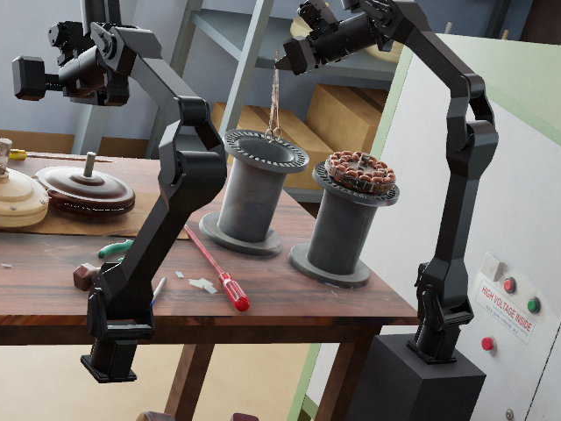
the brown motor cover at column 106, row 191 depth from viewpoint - 2.9 m.
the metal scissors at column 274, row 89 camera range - 2.9 m.
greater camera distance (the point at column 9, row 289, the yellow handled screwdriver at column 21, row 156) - The yellow handled screwdriver at column 21, row 156.
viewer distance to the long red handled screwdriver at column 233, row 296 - 2.8 m.
